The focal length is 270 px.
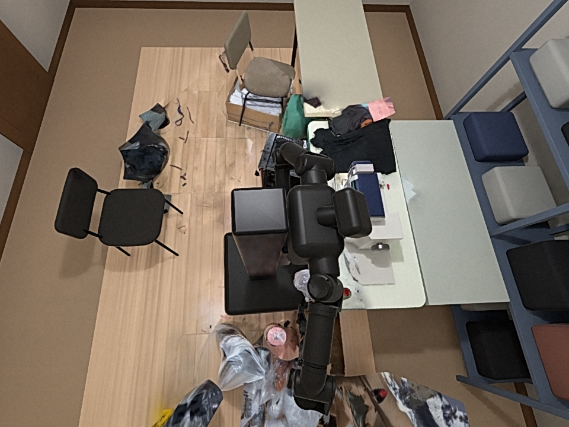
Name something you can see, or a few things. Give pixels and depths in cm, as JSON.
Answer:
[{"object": "pink cloth", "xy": [380, 106], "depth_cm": 183.8}, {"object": "cardboard box", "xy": [260, 118], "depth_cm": 245.6}, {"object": "chair", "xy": [272, 85], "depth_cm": 223.4}]

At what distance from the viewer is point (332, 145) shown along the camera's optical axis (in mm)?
1721

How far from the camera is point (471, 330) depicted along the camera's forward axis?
192.0cm

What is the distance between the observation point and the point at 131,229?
1716 millimetres

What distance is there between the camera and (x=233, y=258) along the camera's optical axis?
74.84 inches

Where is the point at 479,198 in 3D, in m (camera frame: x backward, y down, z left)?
(-1.772, -0.097, -1.225)

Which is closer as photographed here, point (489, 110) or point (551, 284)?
point (551, 284)

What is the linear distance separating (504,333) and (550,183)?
992 mm

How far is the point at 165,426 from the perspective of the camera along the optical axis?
1.516 metres

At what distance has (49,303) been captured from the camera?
1.933 meters

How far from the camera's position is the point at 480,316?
202.0 centimetres

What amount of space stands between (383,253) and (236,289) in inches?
38.24

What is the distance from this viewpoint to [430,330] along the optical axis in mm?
2097

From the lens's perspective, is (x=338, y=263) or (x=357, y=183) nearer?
(x=338, y=263)

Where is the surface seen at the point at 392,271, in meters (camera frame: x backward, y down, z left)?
(-1.506, 0.316, -0.583)

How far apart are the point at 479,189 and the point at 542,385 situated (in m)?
1.086

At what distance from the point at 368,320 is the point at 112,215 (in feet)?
6.429

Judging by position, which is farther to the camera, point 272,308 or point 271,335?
point 272,308
